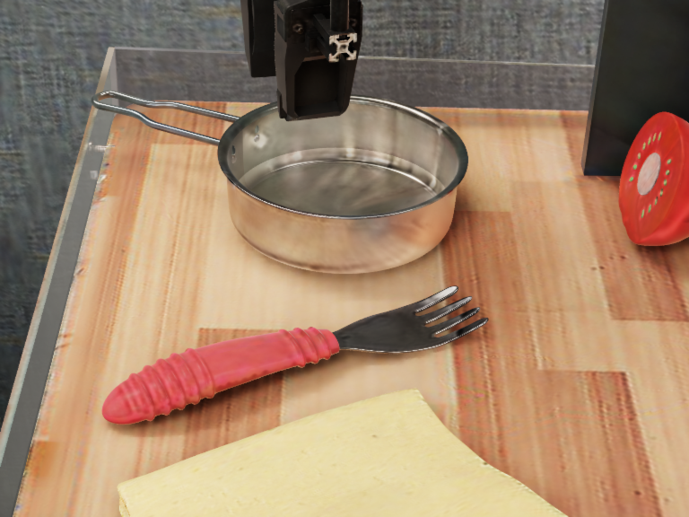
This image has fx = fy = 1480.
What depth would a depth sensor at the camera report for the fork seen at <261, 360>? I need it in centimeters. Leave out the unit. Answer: 50.1
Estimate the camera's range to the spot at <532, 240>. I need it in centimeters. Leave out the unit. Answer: 59.3
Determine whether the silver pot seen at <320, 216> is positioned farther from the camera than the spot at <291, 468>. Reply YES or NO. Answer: YES
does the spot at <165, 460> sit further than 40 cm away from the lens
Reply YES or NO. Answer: YES
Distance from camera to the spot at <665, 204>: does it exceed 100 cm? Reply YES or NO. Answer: NO
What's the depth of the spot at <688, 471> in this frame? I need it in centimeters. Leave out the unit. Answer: 47.9
